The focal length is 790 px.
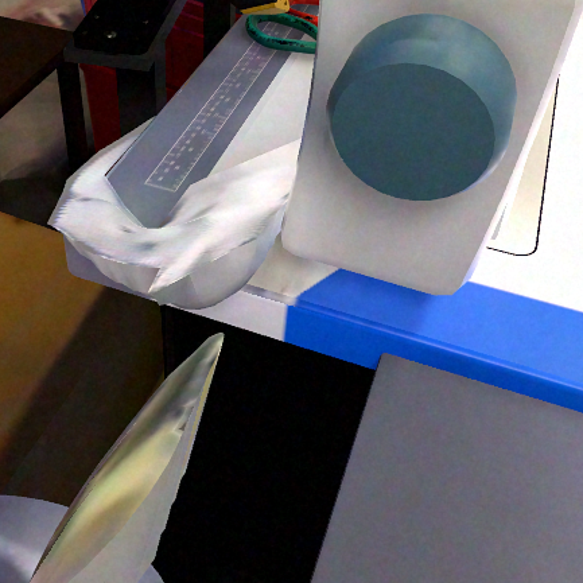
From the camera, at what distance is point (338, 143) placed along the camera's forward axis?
0.339 meters

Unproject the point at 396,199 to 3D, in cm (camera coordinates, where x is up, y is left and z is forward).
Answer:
(4.7, -5.3, 40.5)

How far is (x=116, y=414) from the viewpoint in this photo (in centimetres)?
82.9

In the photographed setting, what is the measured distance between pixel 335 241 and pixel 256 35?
0.337m

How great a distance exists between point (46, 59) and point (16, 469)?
32.07 inches

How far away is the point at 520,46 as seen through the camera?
33.0 cm

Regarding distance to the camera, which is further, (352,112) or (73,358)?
(73,358)

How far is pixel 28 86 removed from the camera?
1200mm

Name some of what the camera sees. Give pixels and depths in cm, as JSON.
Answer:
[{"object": "handwheel", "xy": [439, 140], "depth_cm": 32.1}]

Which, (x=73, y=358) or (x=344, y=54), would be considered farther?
(x=73, y=358)

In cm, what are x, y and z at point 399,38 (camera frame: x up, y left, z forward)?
(10.1, -4.3, 31.1)

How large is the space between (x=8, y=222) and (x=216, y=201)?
15.97 inches

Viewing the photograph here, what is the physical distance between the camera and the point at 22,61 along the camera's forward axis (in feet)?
4.030

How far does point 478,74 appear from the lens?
12.00 inches

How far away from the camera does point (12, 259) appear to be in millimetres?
803

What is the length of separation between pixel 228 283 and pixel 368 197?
9.6cm

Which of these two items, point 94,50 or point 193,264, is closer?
point 193,264

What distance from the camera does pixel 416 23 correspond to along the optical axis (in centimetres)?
31.8
